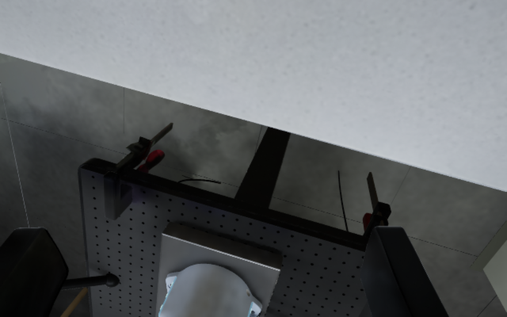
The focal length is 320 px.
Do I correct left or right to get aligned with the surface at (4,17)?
left

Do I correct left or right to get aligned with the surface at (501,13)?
right

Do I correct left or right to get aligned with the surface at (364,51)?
right

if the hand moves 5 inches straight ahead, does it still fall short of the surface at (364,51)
Yes

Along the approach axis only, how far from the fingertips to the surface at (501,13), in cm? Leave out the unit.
20.3

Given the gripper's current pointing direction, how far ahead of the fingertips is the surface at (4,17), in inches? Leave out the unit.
11.7

